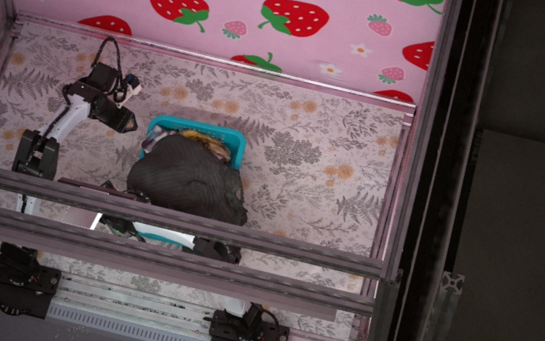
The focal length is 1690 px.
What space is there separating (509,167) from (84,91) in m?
1.182

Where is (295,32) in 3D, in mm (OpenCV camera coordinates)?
(61, -370, 4509)

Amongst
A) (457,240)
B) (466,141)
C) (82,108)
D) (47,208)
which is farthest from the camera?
(457,240)

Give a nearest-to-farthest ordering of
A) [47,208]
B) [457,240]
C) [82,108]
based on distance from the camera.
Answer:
[82,108], [47,208], [457,240]

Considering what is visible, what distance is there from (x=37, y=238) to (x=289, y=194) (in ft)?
4.106

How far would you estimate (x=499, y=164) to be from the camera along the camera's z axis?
4.559 m

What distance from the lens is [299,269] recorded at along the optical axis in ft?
14.423

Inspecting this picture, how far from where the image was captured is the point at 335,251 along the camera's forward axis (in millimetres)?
3131

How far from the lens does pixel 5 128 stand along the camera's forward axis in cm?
456.1

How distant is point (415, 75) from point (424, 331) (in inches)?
50.57

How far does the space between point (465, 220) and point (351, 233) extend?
310 mm

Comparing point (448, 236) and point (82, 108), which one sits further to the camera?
point (82, 108)

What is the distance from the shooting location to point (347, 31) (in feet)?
14.573

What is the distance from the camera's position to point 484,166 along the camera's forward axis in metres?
4.555

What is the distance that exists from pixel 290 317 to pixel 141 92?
0.776 metres

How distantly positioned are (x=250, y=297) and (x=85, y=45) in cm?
157.1

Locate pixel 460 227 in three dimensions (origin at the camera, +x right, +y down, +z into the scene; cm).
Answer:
(59.2, 17.9, 531.4)

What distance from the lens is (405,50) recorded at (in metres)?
4.446

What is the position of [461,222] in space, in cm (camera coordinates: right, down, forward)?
(59.7, 16.5, 532.2)

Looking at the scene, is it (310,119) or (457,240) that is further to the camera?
(457,240)

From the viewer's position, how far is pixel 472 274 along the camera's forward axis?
4.407m

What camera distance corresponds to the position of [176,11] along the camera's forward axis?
4.574 metres

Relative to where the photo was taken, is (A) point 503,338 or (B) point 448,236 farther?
(A) point 503,338
